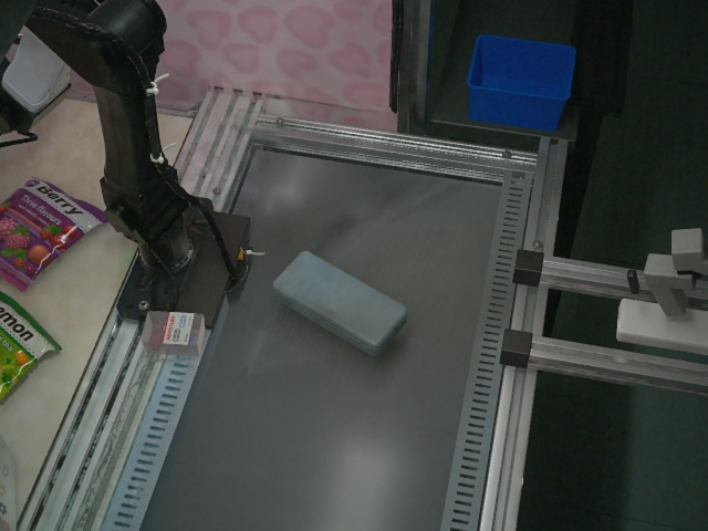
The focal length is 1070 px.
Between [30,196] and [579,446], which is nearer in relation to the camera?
[30,196]

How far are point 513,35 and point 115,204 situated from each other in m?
0.732

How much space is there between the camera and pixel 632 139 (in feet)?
8.400

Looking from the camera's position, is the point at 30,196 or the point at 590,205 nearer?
the point at 30,196

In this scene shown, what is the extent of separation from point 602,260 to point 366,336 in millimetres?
1185

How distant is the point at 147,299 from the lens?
4.403ft

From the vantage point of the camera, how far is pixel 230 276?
138.0 centimetres

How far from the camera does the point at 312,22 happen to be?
4.783 ft

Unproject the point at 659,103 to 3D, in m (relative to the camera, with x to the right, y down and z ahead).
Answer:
(0.753, -0.399, 2.633)

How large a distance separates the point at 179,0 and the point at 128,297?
432mm

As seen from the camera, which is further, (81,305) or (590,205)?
(590,205)

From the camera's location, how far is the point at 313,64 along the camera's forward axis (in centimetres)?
151.8

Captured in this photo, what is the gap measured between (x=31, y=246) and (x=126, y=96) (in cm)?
35.8

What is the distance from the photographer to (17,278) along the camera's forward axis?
1.376 meters

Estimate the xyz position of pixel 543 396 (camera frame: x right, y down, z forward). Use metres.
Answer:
(0.379, 0.262, 2.140)

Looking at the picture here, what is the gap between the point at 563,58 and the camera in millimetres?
1576

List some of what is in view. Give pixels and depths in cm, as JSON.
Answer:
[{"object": "grey case", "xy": [315, 298], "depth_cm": 132.2}]

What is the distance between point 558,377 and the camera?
2166 mm
